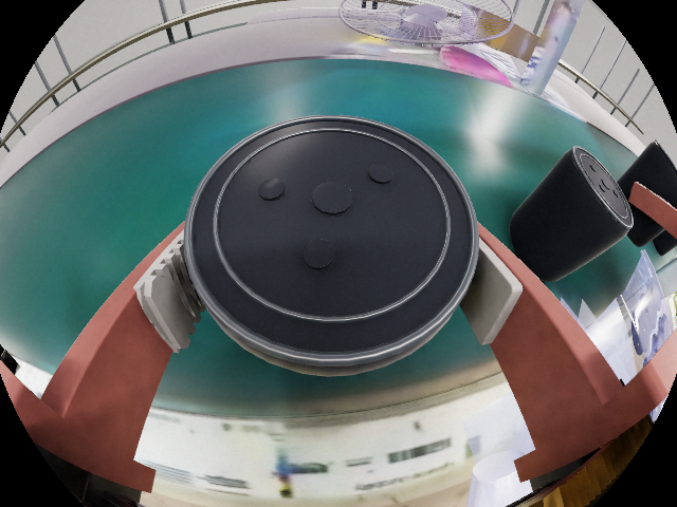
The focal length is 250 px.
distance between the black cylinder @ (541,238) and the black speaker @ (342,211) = 16 cm.
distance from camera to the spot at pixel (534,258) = 14 cm.
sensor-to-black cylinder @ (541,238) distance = 13 cm.
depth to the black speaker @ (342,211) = 5 cm.
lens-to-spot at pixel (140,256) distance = 14 cm.
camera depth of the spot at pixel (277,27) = 42 cm.
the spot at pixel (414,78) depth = 28 cm.
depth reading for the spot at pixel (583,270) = 15 cm.
